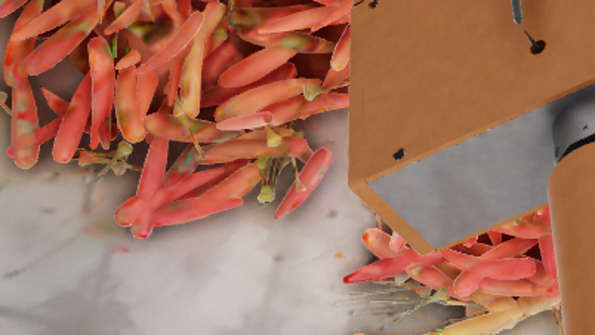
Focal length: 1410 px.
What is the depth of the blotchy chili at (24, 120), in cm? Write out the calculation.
True span ≈ 4.5 cm
Endpoints: (22, 84), (27, 168)
Apparent span = √((27 - 22)² + (168 - 84)²) = 84 px
Depth = focal length · true span / apparent span = 1410 · 4.5 / 84 = 75.5 cm
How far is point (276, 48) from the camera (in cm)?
71.8
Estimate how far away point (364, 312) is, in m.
0.694
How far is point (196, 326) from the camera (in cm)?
69.0
